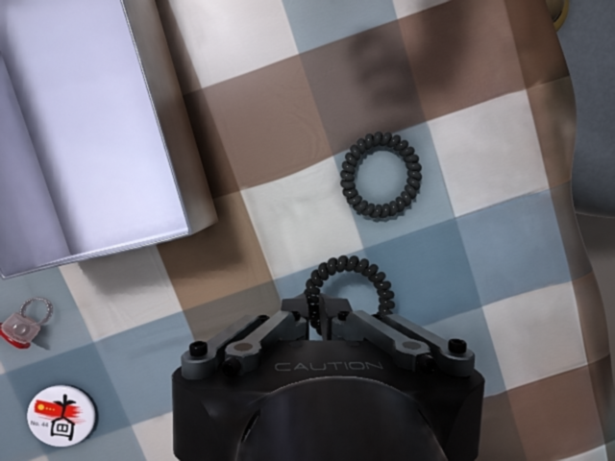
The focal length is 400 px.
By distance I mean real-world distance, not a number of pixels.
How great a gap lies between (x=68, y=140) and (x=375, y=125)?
0.192 meters

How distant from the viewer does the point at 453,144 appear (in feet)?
0.850

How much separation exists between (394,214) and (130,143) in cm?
17.2

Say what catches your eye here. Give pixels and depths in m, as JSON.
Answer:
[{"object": "white pin badge", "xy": [50, 419], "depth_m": 0.270}, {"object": "black coil hair tie", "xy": [342, 259], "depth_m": 0.223}]

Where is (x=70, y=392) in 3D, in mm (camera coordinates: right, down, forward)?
(-160, 109, 269)

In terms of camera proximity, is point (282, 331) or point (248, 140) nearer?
point (282, 331)

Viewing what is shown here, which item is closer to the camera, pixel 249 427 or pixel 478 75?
pixel 249 427

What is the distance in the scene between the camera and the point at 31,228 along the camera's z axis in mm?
227

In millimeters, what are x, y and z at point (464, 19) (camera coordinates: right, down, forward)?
(98, -131, 248)

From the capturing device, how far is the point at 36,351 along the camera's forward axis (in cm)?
27.0

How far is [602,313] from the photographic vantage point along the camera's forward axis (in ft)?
0.917

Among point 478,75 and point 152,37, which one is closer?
point 152,37

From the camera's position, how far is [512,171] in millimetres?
262

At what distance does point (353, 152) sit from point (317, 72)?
0.055 meters

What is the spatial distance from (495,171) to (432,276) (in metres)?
0.080

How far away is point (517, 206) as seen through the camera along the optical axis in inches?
10.46

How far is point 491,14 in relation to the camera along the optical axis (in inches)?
9.72

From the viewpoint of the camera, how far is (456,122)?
0.257 meters
